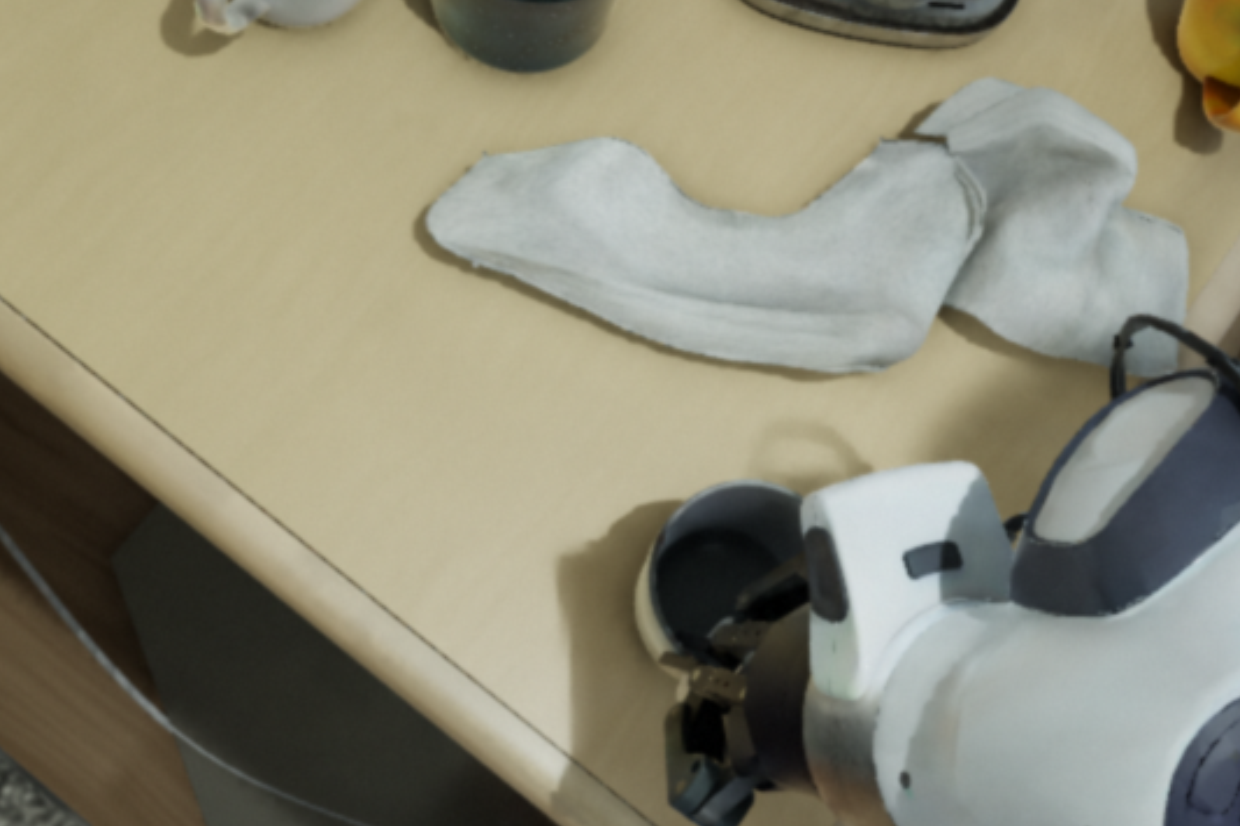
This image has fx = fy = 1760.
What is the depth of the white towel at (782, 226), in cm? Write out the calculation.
Actual size ~ 38.1 cm
Edge pixels: (430, 234), (1164, 219)
Size in the image = sqrt((1164 - 430)**2 + (234 - 219)**2) = 734 px
Distance from the camera = focal length * actual size / size in the image = 1760 * 38.1 / 734 = 91.4 cm
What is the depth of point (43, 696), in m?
1.583
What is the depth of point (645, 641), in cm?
83.9
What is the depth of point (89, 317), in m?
0.888
